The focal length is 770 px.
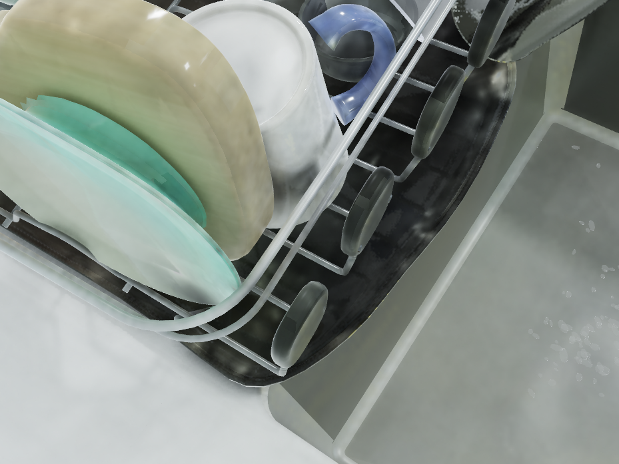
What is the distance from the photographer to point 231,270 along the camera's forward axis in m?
0.32

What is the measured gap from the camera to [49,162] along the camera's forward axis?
1.145 feet

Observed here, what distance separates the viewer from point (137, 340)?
18.62 inches

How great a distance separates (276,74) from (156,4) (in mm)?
264

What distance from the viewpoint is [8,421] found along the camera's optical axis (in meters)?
0.47

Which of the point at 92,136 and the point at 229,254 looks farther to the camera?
the point at 229,254

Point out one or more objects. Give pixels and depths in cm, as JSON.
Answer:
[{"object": "dish rack", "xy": [435, 126], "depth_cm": 35.0}]

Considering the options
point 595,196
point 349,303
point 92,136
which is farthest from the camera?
point 595,196

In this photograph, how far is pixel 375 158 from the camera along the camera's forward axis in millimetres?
486

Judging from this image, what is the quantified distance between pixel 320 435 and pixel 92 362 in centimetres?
20.9

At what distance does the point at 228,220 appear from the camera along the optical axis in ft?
1.15

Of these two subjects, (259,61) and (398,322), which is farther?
(398,322)

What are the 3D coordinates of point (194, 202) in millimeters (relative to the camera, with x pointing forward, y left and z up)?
(343, 51, 13)

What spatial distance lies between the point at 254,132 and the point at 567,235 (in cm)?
45.7

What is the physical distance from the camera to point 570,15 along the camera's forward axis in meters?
0.41

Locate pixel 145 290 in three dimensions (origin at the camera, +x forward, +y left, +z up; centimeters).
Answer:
(42.1, 8.9, -3.2)

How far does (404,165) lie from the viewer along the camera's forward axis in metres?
0.48

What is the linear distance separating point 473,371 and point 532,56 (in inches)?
10.51
